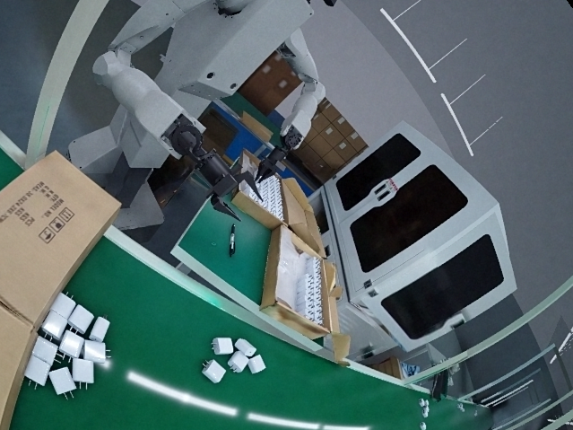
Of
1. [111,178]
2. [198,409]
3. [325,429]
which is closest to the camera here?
[198,409]

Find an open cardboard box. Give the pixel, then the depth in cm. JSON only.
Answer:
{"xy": [308, 225], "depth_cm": 133.6}

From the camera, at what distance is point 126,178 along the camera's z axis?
0.955 meters

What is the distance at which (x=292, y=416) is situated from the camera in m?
0.602

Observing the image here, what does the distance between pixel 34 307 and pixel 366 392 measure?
121.7 cm

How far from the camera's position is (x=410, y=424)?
1020 mm

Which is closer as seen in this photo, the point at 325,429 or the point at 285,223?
the point at 325,429

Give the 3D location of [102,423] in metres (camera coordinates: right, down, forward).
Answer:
(-0.329, 0.380, 0.272)

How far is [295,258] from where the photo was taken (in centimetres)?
102.8

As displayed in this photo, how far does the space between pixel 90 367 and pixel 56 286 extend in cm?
16.2

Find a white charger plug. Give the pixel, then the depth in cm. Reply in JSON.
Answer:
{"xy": [74, 346], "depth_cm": 31.2}

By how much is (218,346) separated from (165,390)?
183 millimetres

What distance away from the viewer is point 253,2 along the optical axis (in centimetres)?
57.3

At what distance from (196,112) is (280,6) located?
0.498m

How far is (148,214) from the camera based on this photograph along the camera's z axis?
48.04 inches

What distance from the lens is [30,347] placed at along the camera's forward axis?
233 mm

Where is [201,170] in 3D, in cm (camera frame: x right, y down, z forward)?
(-18.2, -9.8, 52.8)

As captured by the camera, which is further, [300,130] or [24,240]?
[300,130]

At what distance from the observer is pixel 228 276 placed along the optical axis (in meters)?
0.693

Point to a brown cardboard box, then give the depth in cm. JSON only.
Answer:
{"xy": [69, 211], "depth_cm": 42.1}
